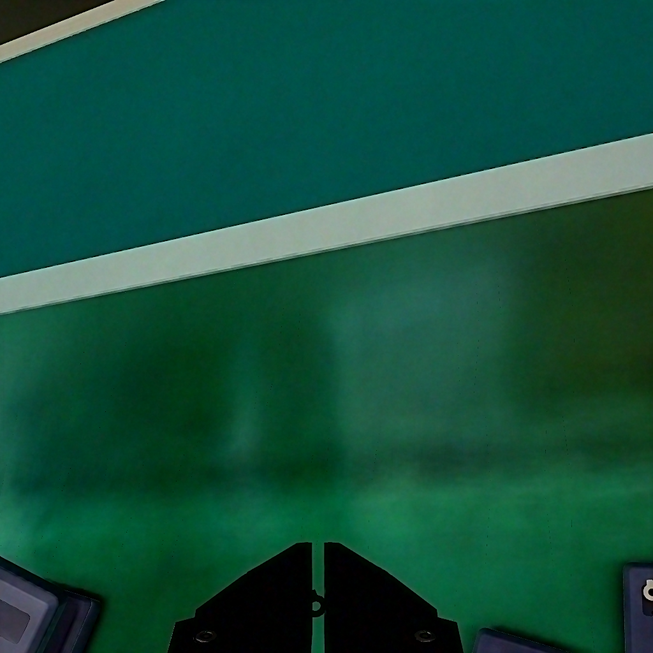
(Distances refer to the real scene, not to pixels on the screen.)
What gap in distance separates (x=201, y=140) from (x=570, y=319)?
0.361 m

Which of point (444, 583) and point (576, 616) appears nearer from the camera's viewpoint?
point (576, 616)

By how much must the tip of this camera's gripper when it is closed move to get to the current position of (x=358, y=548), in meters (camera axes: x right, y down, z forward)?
(0.018, 0.036, 0.162)

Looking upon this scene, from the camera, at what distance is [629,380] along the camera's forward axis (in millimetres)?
361

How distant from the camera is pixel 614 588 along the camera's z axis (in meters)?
0.315

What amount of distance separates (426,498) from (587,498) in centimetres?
7.6

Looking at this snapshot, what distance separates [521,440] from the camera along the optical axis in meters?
0.368

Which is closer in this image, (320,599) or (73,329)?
(320,599)

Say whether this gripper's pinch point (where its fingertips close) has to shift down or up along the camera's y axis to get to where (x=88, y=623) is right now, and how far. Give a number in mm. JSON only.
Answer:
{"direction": "down", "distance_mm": 87}

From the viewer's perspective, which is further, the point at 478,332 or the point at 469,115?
the point at 469,115

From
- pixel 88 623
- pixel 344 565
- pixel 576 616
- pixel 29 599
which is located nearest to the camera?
pixel 344 565

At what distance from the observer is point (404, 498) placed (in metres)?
0.377

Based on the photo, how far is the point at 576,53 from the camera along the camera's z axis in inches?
19.45

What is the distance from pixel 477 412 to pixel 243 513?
138 millimetres

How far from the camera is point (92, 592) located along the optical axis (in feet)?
1.399

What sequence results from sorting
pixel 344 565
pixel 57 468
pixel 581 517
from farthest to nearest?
pixel 57 468, pixel 581 517, pixel 344 565

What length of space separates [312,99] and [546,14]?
181mm

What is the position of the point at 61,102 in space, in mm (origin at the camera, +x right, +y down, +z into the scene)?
(-271, -228, 773)

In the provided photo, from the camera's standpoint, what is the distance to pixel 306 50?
633mm

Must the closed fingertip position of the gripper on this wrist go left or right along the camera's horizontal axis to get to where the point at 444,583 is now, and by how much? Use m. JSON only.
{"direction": "right", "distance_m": 0.056}

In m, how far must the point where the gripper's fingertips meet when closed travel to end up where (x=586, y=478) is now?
0.180

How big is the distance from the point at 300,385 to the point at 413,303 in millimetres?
82

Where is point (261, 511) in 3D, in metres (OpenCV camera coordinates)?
(-0.035, 0.100, 0.408)

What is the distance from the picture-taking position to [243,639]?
163 millimetres

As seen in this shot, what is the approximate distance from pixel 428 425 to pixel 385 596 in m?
0.216

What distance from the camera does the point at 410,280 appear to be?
45.2 centimetres

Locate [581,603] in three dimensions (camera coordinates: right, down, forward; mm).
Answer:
(107, 116, 317)
